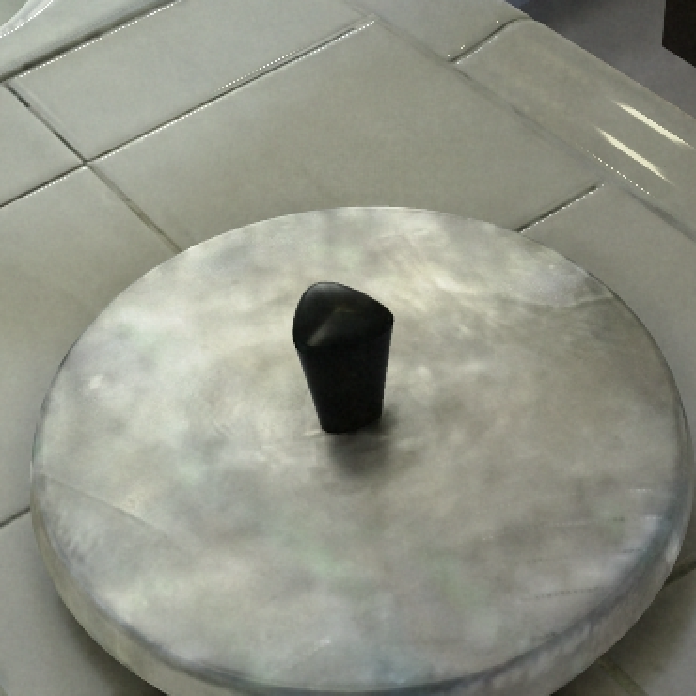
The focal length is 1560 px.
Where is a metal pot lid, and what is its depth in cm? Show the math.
Location: (335, 461)
Edge pixels: (32, 451), (694, 451)
Size in pixels = 694 - 32 = 662 px
True size ~ 15.3 cm
Distance = focal length * true size / size in pixels = 1560 * 15.3 / 662 = 36.1 cm
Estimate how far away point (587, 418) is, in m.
0.358
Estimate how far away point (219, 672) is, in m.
0.326
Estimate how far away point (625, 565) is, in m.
0.331
